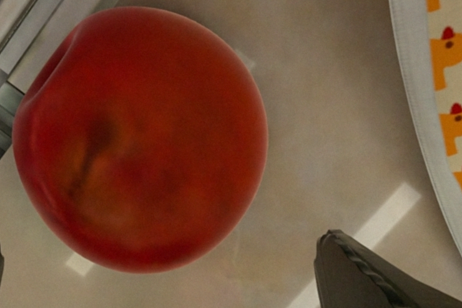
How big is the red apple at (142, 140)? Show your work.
Physical size ≈ 7.1 cm
Edge pixels: (66, 245), (219, 37)
Size in the image = √((219 − 66)² + (245 − 37)²) = 258 px
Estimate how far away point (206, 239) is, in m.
0.15
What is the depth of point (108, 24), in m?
0.15
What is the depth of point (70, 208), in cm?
14.7
